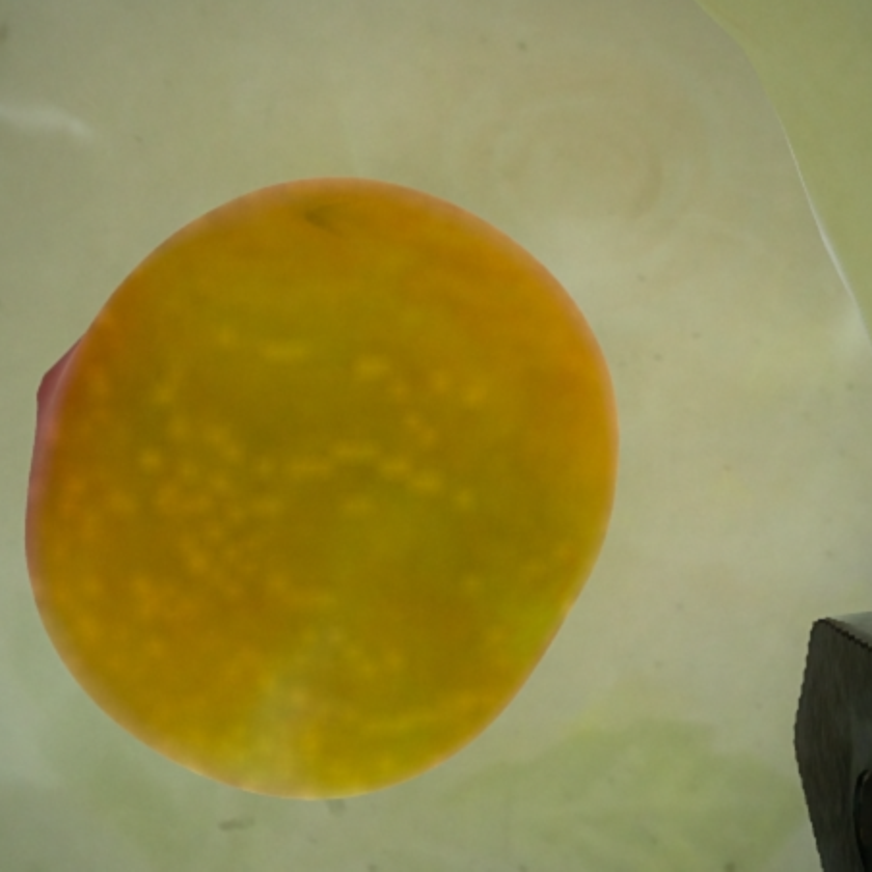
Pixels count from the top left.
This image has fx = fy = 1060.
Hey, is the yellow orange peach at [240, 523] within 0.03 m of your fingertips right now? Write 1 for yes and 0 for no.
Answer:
1
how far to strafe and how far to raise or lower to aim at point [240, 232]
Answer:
0.005 m to the left, then 0.033 m up
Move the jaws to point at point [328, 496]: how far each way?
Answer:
0.004 m to the right, then 0.013 m up
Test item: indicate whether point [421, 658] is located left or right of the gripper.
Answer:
Right
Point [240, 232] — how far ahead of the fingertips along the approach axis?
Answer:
About 0.024 m
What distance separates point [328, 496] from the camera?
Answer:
About 0.089 m
